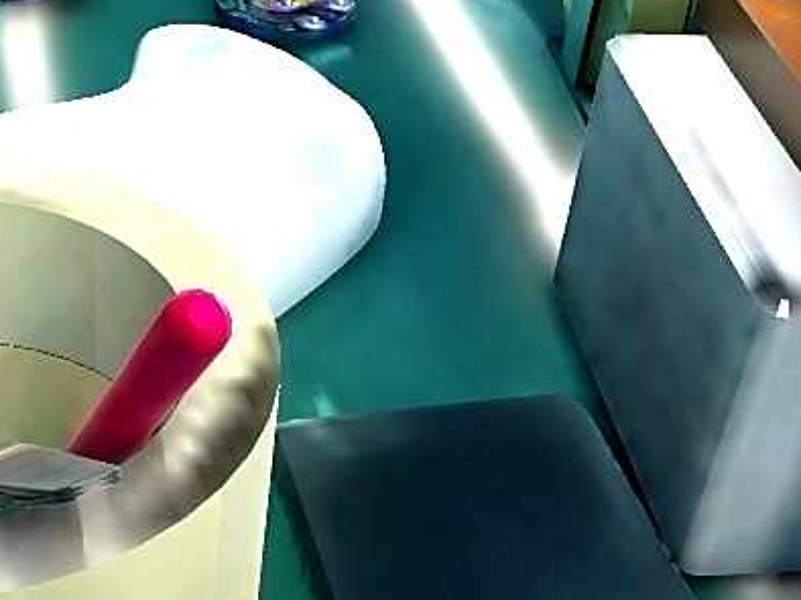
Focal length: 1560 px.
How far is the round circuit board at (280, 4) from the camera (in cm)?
44.4
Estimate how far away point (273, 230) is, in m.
0.327
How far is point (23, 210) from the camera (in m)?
0.252
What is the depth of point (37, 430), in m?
0.281
